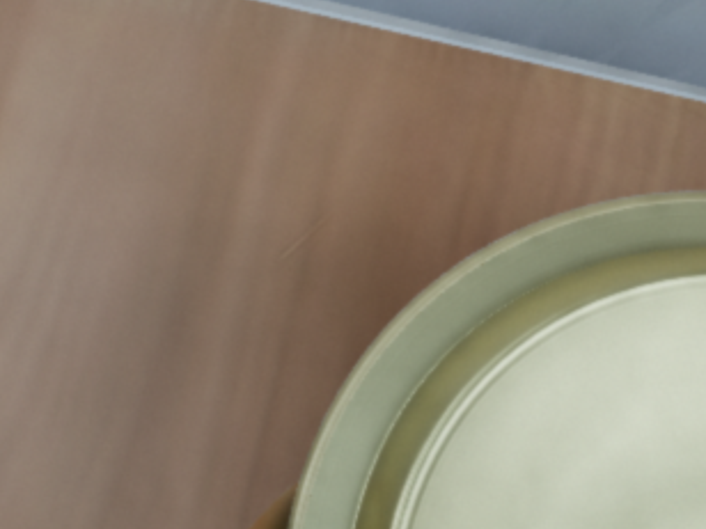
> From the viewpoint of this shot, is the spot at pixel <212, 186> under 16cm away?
No
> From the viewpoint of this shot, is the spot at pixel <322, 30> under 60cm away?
Yes
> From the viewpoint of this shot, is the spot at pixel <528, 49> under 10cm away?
No
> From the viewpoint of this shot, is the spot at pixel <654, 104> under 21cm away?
No
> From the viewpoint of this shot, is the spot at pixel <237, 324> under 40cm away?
Yes
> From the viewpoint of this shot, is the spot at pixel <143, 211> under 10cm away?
No
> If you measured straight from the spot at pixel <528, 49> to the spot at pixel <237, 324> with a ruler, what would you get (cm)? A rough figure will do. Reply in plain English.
Best guess: 14cm.
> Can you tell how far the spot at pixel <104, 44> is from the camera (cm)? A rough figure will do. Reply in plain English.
Depth: 23cm.
